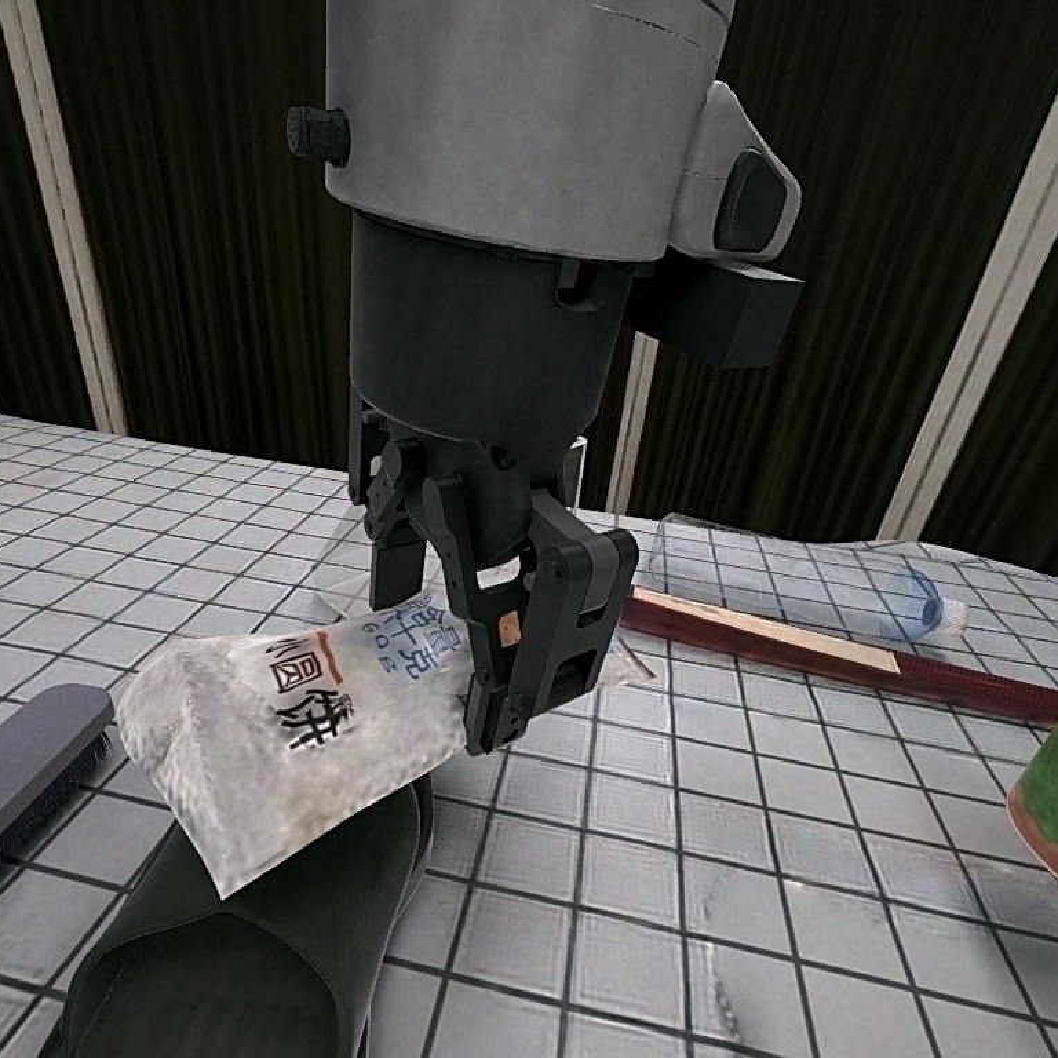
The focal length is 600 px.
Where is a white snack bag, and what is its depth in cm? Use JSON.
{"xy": [245, 704], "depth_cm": 18.9}
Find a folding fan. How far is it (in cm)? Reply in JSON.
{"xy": [695, 621], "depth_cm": 42.9}
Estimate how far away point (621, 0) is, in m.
0.104
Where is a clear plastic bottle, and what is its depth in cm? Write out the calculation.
Pixel: (907, 612)
Endpoints: (789, 611), (806, 547)
Span in the image = √((806 − 789)² + (611 − 547)²) = 66 px
Physical span ≈ 5.2 cm
Distance = focal length × physical span ÷ span in the image = 600 × 5.2 ÷ 66 = 47.3 cm
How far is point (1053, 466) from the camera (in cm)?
74.8
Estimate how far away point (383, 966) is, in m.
0.239
